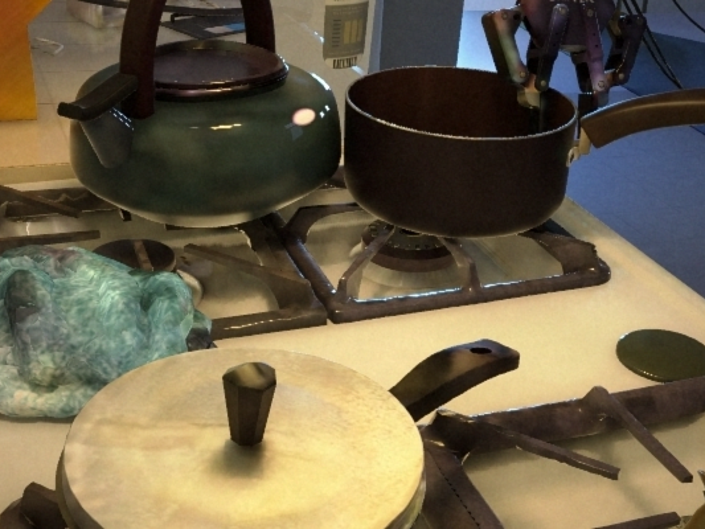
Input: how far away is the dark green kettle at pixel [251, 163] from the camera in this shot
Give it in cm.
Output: 76.2 cm, roughly.
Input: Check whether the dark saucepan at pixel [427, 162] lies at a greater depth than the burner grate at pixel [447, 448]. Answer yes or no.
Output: Yes.
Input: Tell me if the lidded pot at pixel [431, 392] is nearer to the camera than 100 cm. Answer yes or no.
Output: Yes.
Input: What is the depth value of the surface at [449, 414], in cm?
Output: Somewhere near 60.1 cm.
